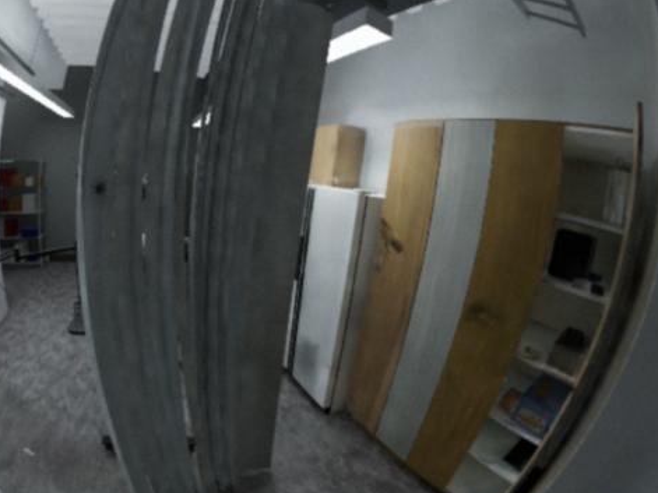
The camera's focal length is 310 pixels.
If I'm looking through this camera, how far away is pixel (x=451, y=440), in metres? 1.364
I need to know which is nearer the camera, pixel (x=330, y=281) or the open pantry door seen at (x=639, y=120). open pantry door seen at (x=639, y=120)
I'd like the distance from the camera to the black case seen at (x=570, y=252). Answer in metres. 1.055
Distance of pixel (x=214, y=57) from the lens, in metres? 0.878
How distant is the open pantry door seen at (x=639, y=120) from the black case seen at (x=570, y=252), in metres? 0.674
